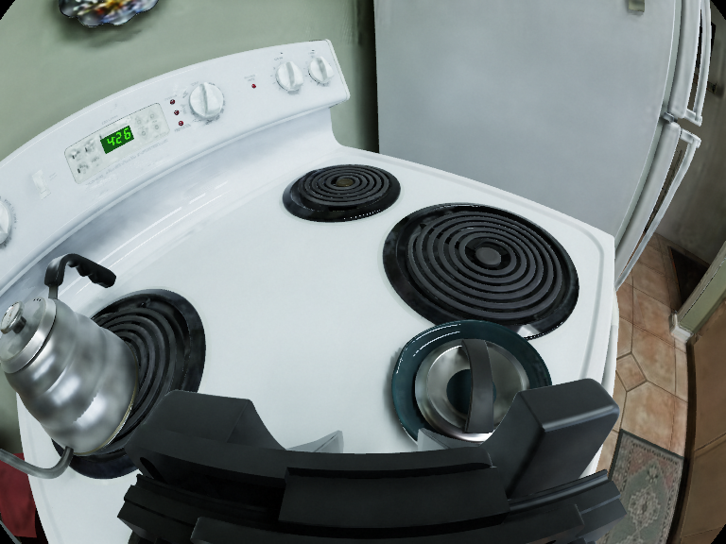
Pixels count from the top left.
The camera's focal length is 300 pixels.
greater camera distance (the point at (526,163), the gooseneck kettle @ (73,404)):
The point at (526,163)
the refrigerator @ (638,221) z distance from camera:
46.4 cm
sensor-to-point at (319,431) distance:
21.0 cm
